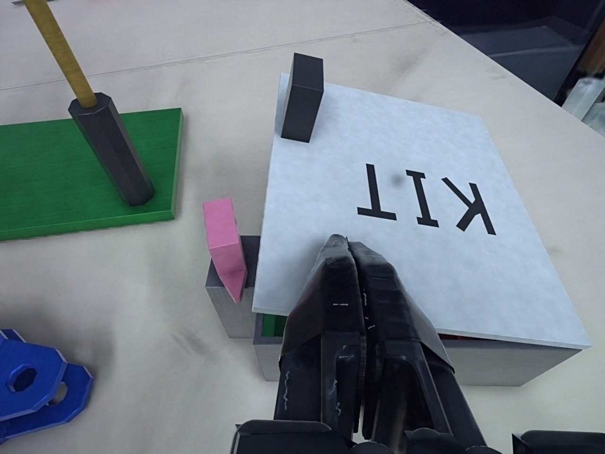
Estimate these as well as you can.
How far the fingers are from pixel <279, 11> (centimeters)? 39.2
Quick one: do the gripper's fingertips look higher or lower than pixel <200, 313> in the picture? higher
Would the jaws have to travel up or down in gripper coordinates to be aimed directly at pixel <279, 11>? up
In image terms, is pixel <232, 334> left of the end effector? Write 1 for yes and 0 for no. 1
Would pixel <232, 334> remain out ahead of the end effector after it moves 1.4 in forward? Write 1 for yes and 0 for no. 0
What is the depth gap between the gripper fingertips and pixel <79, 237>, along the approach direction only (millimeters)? 80
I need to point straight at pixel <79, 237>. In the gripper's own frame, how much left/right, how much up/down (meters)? left by 0.147; down by 0.047
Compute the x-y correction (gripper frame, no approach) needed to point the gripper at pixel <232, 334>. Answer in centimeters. left by 4.6; down by 6.2
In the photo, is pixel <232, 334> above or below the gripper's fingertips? below
